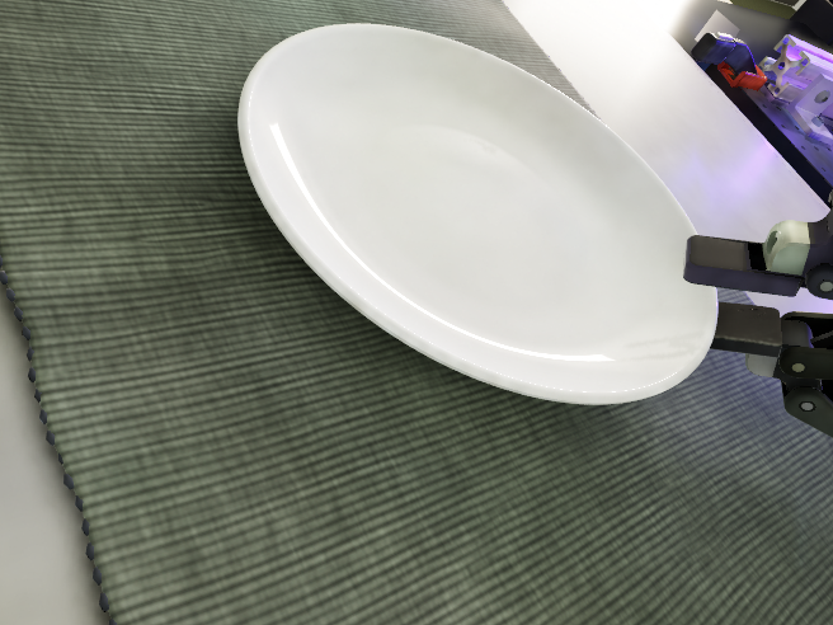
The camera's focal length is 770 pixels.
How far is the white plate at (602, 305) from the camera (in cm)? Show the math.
Actual size ~ 19.1 cm
Edges: (255, 66), (700, 363)
Size in pixels = sqrt((700 - 255)**2 + (363 - 66)**2) = 535 px
Distance from the camera = focal length * actual size / size in pixels = 770 * 19.1 / 535 = 27.5 cm
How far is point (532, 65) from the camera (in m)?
0.448
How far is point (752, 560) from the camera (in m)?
0.269
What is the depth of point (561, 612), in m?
0.218
